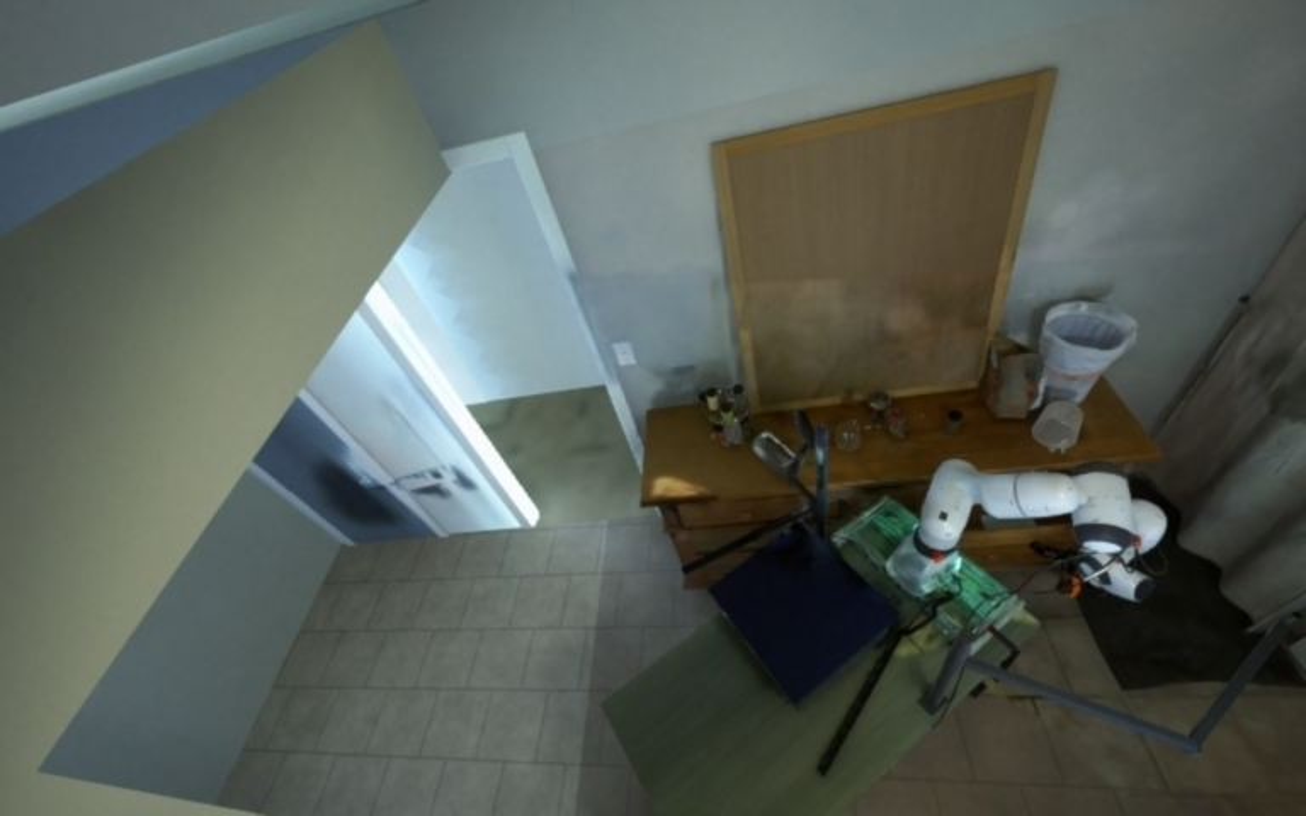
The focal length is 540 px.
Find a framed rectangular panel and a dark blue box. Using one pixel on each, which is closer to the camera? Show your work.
Framed rectangular panel: pixel (902, 300), depth: about 185.4 cm
Dark blue box: pixel (815, 640), depth: about 151.9 cm
Comparison: 151.9 < 185.4
Closer to the camera: dark blue box
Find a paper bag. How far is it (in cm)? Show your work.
Position in the image: (1022, 371)
Edge pixels: (1003, 416), (1021, 343)
Apparent span = sqrt((1021 - 1003)^2 + (416 - 343)^2) = 75 px
Actual span: about 26.3 cm
Depth = focal length * actual span / apparent span = 540 * 26.3 / 75 = 189.4 cm
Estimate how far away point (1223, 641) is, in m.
2.070
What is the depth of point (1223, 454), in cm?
205.7
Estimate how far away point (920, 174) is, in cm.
157.9
